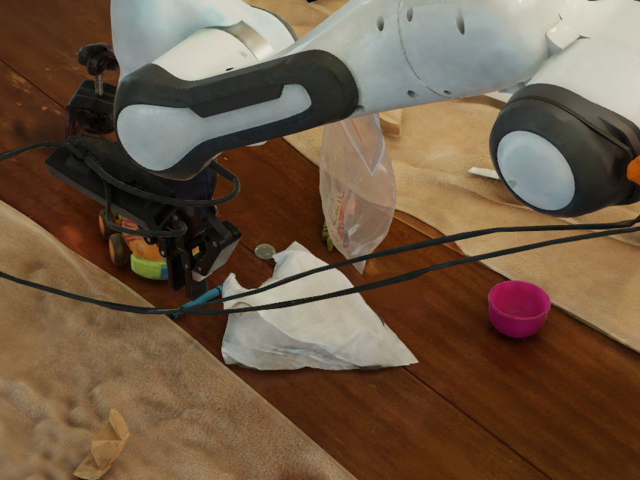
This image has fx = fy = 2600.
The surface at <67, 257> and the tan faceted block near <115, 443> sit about 0.31 m from each other.
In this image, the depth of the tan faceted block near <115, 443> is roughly 2.23 m.
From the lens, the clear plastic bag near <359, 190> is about 2.49 m away.
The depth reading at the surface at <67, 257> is 2.49 m.
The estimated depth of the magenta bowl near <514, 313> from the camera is 2.49 m.
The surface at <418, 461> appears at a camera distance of 2.32 m.
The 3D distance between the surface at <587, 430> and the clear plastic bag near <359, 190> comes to 0.32 m.
